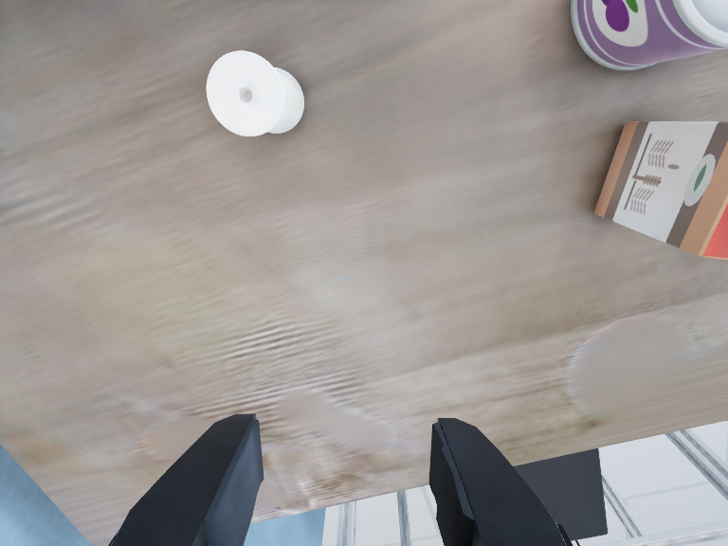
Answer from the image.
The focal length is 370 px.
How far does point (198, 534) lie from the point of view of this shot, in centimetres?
7.2 centimetres

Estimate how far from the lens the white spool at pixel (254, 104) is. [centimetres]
14.2 centimetres

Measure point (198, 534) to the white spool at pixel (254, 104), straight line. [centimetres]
13.4 centimetres

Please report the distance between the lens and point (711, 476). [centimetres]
41.3 centimetres

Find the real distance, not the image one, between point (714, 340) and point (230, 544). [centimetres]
29.3 centimetres

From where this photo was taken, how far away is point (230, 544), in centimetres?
8.5 centimetres

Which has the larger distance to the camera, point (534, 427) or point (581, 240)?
point (534, 427)

